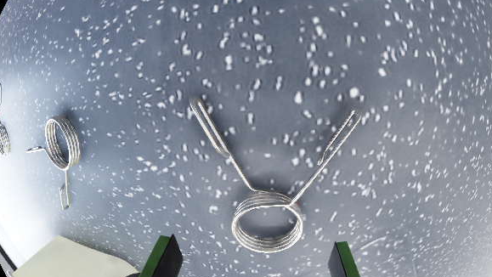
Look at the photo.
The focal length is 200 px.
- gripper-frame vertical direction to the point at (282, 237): down
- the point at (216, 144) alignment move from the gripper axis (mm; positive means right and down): [-26, -45]
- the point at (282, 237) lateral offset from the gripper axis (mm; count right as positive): 21
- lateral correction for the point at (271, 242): right
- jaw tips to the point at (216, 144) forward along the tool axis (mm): 38
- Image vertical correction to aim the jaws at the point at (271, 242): down
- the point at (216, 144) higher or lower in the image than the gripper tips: higher
